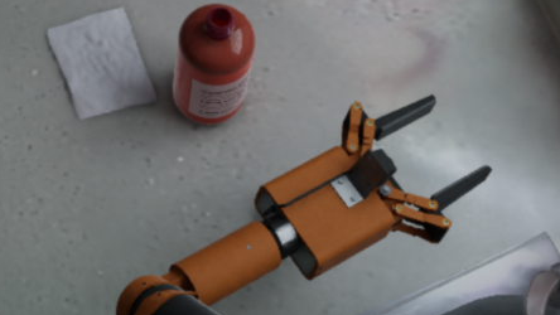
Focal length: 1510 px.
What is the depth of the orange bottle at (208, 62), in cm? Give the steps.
Actual size ≈ 6.7 cm
Endpoints: (176, 58), (250, 69)
Apparent size = √((250 - 176)² + (69 - 58)²) = 75 px
Distance = focal length · actual size / apparent size = 1510 · 6.7 / 75 = 134.9 cm
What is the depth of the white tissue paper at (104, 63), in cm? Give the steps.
Actual size ≈ 7.5 cm
Endpoints: (65, 78), (138, 51)
Apparent size = √((138 - 65)² + (78 - 51)²) = 78 px
Distance = focal length · actual size / apparent size = 1510 · 7.5 / 78 = 145.2 cm
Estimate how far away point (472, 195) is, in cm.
142.9
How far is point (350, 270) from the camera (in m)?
1.38
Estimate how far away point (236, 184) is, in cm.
140.8
